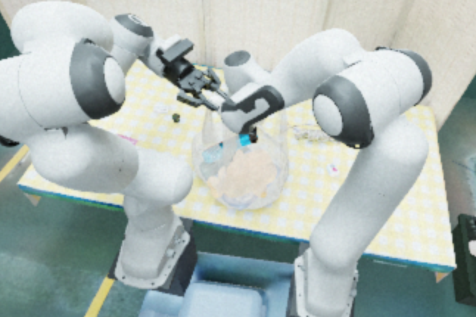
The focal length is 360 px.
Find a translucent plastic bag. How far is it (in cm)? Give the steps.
Location: (258, 168)
Endpoints: (191, 158), (288, 158)
Size in pixels = 288 − 191 = 97 px
Actual size ≈ 31.0 cm
Depth = focal length × actual size / size in pixels = 360 × 31.0 / 97 = 115.1 cm
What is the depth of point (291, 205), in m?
1.181
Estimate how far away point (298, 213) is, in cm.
116.7
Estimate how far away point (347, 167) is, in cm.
130.6
